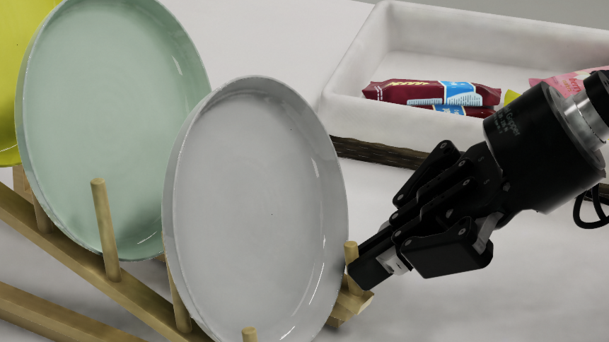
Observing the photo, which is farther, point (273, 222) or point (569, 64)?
point (569, 64)

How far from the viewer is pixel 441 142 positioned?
137.2 cm

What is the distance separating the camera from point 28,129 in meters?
1.274

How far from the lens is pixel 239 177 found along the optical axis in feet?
4.246

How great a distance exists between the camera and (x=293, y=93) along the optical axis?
1.321m

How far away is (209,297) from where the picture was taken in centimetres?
126.1

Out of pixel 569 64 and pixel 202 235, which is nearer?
pixel 202 235

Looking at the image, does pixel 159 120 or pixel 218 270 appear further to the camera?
pixel 159 120

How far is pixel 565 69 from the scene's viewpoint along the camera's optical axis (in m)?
1.710

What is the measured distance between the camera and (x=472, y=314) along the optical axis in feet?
4.585

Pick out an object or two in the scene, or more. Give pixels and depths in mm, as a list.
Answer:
- grey plate (220, 230): 1275 mm

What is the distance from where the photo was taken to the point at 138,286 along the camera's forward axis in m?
1.297

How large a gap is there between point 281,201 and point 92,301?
16.1cm

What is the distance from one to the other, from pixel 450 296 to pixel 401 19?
1.230 feet

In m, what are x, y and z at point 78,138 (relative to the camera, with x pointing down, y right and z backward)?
(-0.021, -0.145, -1.307)

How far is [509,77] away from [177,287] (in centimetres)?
55.7

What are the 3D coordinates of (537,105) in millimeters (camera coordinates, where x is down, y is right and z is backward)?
(-41, 147, -1278)

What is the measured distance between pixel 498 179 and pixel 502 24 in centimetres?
43.0
